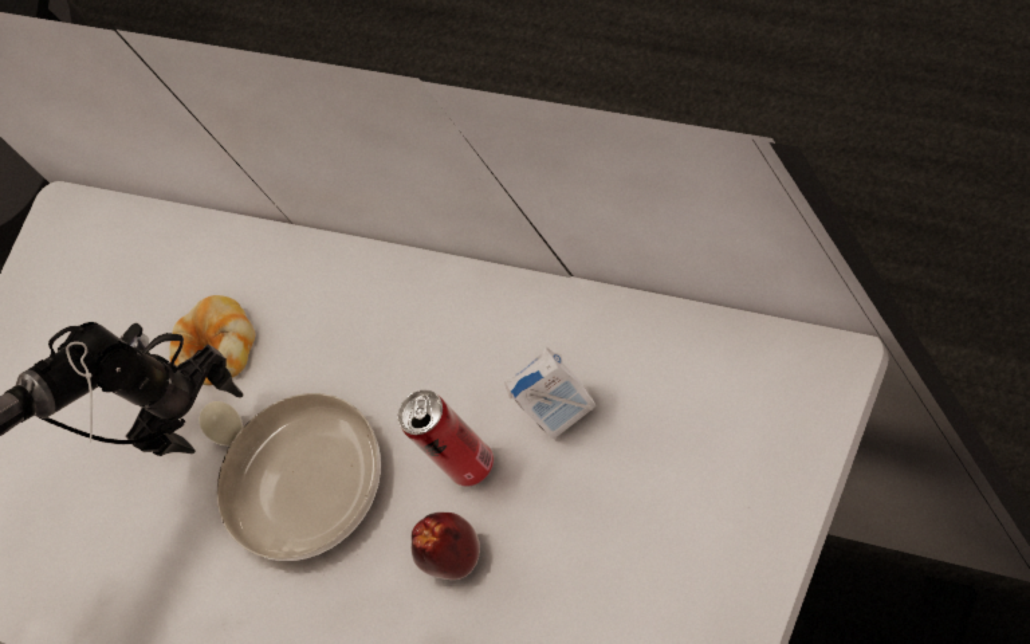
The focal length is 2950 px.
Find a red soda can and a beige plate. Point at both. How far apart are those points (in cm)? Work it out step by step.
Red soda can: pixel (458, 459), depth ~ 328.8 cm
Beige plate: pixel (298, 482), depth ~ 343.9 cm
Offset across the image ~ 19.2 cm
Depth offset = 343.9 - 328.8 = 15.1 cm
Straight-line distance = sqrt(offset across the image**2 + depth offset**2) = sqrt(19.2**2 + 15.1**2) = 24.4 cm
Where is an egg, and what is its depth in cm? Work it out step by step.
Position in the image: (217, 428)
Edges: (202, 409), (236, 434)
Span in pixels = sqrt((236 - 202)**2 + (434 - 409)**2) = 42 px
True span ~ 5.2 cm
Depth = focal length * true span / span in pixels = 2950 * 5.2 / 42 = 365.2 cm
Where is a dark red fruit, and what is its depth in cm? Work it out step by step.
Position in the image: (453, 545)
Edges: (445, 512), (445, 579)
Span in pixels = 579 - 512 = 67 px
True span ~ 7.5 cm
Depth = focal length * true span / span in pixels = 2950 * 7.5 / 67 = 330.2 cm
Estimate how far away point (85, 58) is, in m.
3.372
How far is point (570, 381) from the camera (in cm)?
327.5
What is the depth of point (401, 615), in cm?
330.7
